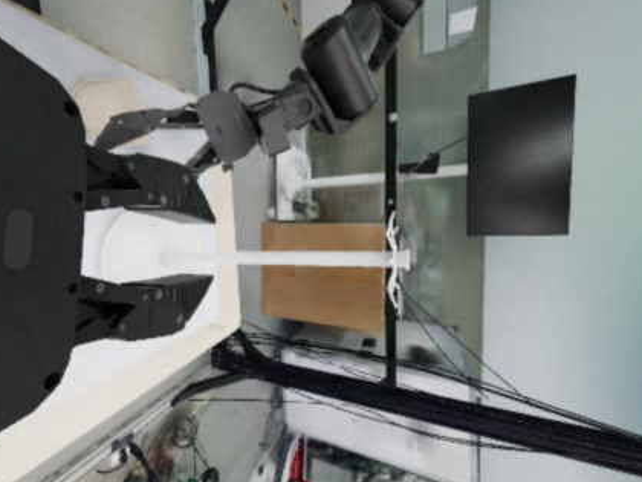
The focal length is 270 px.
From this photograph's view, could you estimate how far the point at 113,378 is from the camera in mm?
409

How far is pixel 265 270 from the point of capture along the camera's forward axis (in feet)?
6.520

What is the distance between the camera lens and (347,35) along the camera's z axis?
0.346 m

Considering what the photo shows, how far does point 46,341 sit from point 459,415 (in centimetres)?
136.6

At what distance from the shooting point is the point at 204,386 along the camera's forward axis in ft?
4.138

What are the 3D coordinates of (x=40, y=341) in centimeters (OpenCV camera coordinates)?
(-6.6, 2.4, 5.5)

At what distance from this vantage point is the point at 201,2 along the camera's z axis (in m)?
1.351

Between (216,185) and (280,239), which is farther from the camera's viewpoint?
(280,239)

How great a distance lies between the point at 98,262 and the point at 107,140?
194 millimetres

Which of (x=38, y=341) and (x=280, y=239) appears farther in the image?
(x=280, y=239)

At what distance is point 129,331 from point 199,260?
13.45 inches

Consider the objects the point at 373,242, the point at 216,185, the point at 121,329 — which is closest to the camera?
the point at 121,329

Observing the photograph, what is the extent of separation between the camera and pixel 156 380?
1.592 feet

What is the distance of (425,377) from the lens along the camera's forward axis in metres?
1.765

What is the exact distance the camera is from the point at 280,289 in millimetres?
1975

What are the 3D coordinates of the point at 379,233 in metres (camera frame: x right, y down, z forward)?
(0.389, -0.054, 1.898)

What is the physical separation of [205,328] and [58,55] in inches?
21.57
